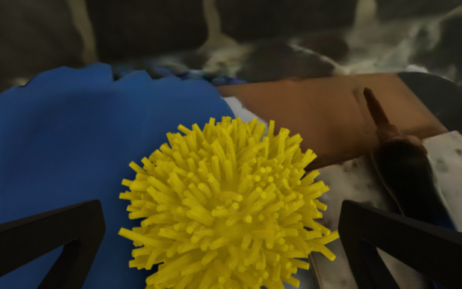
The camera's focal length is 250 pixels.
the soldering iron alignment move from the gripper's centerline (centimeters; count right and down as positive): (+9, +0)
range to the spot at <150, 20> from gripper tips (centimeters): 27
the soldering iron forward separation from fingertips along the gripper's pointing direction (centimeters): 3
